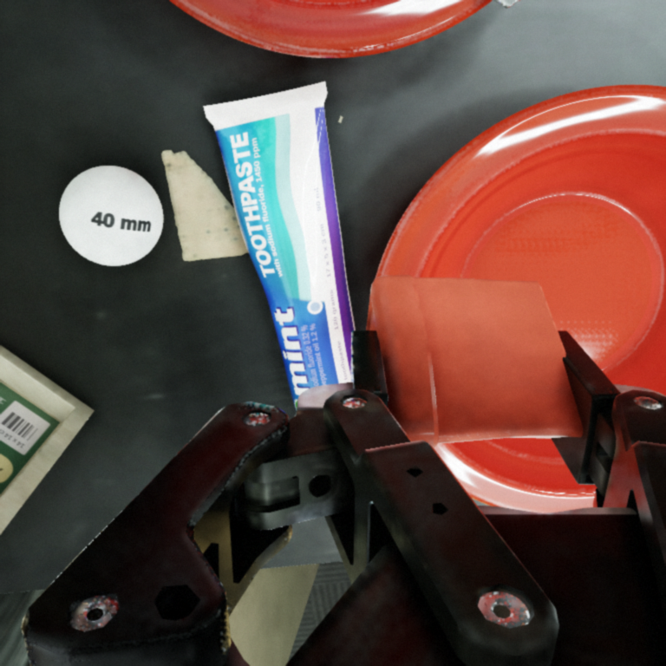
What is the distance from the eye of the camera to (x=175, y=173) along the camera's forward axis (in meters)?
0.277

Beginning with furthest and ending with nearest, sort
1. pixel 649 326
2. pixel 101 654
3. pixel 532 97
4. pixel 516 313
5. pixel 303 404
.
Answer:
pixel 649 326 → pixel 532 97 → pixel 516 313 → pixel 303 404 → pixel 101 654

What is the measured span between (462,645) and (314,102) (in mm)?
220

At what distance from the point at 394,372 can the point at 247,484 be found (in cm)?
4.4

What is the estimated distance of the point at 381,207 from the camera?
283mm

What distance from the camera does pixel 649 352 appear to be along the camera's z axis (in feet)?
0.980

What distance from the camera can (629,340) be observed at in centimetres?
30.3

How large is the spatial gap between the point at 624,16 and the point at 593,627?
0.832ft

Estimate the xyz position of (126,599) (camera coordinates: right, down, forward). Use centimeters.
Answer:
(-2.5, 3.3, 7.9)

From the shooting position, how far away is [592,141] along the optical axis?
0.230 m

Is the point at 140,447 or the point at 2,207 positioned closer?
the point at 2,207

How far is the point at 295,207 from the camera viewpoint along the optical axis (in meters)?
0.258

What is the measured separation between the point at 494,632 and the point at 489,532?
1.6 cm

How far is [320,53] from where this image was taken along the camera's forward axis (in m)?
0.216

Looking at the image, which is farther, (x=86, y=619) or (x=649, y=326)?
(x=649, y=326)

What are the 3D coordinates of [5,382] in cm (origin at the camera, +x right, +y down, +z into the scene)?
(-15.3, 2.3, 30.3)

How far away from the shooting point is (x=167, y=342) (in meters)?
0.305
